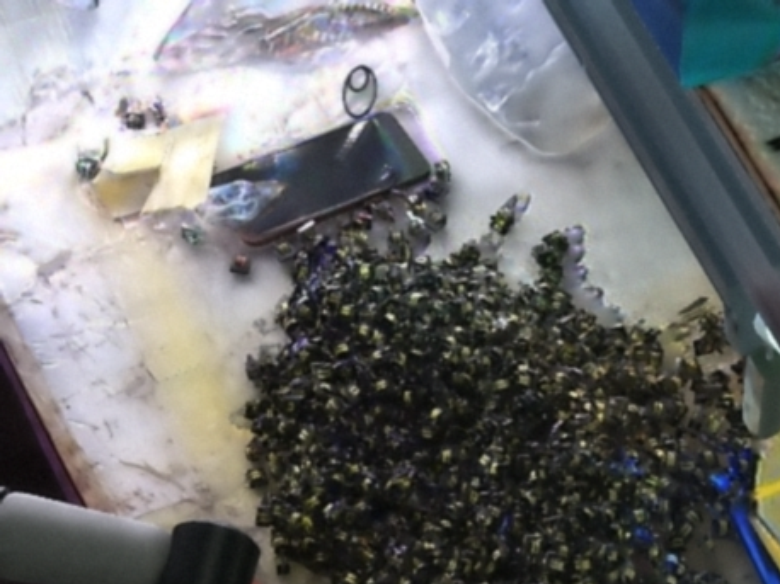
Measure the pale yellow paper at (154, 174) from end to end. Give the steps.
True size ≈ 9.9 cm
Endpoints: (97, 189), (214, 159)
Size in pixels = √((214 - 97)² + (189 - 159)²) = 121 px
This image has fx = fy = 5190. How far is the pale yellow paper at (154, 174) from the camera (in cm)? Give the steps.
Depth = focal length · true size / size in pixels = 5190 · 9.9 / 121 = 424.6 cm
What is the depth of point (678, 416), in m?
3.955
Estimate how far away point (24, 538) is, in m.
3.602
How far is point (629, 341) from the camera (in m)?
4.003
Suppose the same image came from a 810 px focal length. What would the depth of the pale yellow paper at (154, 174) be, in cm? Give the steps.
Depth = focal length · true size / size in pixels = 810 · 9.9 / 121 = 66.3 cm
